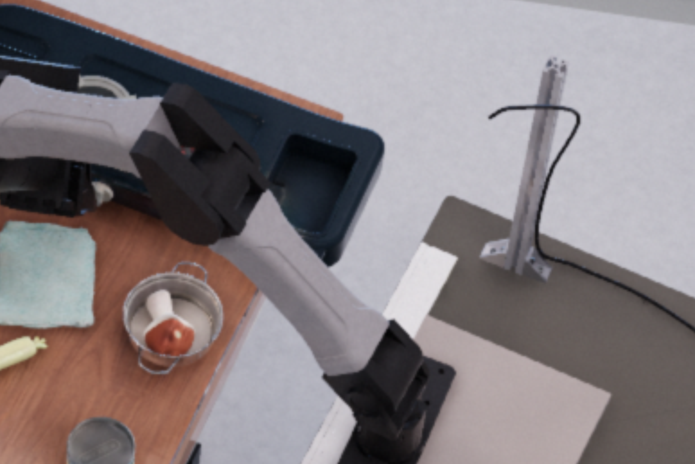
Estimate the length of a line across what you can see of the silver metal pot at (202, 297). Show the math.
Real span ≈ 10.2 cm
Edges: (129, 339), (218, 297)
Span in pixels = √((218 - 129)² + (339 - 297)²) = 98 px
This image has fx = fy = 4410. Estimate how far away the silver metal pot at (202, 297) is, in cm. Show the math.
Depth = focal length × real span / span in pixels = 4410 × 10.2 / 98 = 459.0 cm
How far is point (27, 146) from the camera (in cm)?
414.5
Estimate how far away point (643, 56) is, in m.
5.486
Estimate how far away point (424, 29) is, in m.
5.480
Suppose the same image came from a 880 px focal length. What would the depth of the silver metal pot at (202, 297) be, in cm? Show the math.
Depth = focal length × real span / span in pixels = 880 × 10.2 / 98 = 91.6 cm
